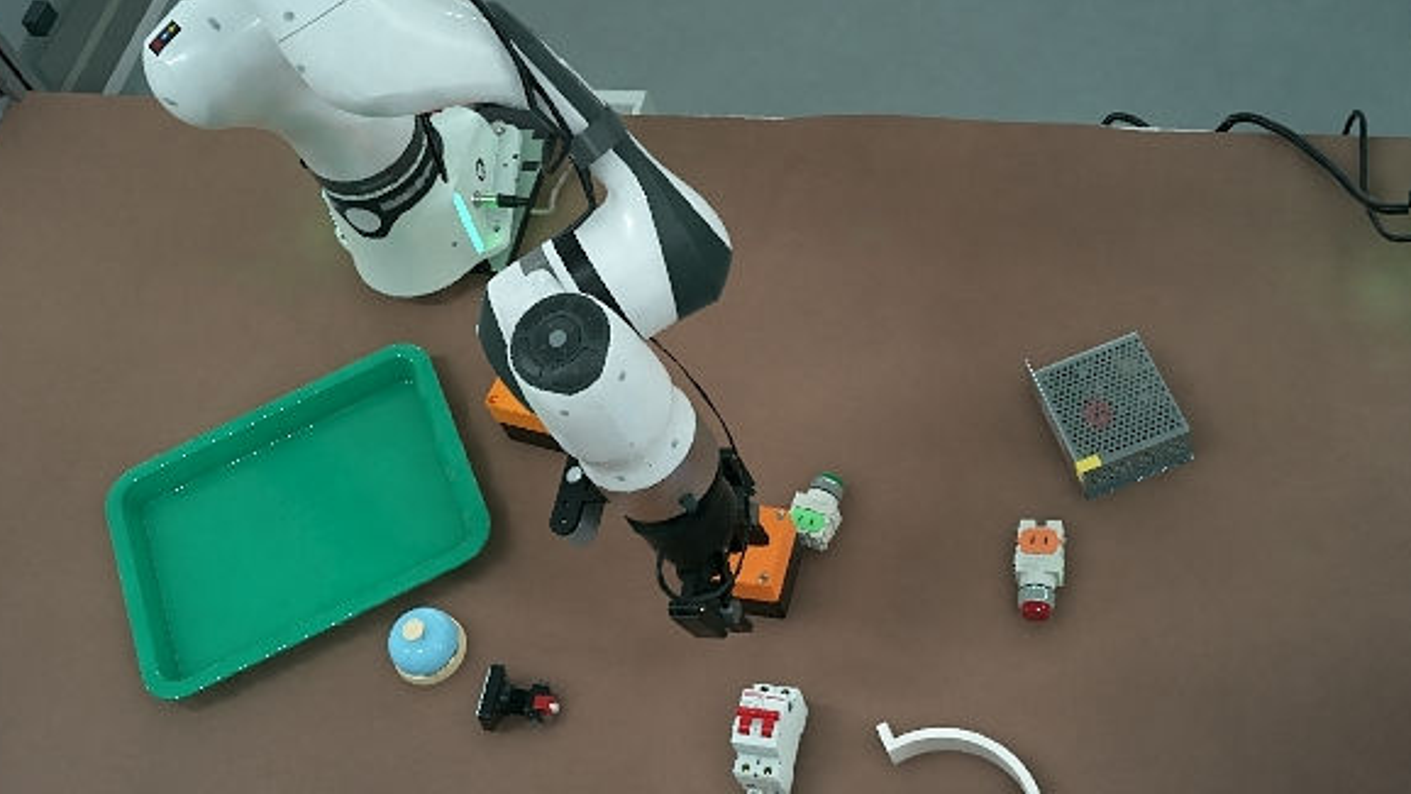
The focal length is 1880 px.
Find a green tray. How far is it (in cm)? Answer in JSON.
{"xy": [313, 550], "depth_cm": 172.9}
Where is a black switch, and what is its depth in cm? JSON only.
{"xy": [501, 690], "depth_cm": 157.5}
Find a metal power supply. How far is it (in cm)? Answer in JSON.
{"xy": [1092, 421], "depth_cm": 157.5}
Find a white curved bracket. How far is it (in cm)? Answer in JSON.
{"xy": [960, 739], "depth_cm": 146.0}
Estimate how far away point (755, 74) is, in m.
2.988
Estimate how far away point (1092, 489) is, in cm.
157.7
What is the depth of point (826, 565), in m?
1.603
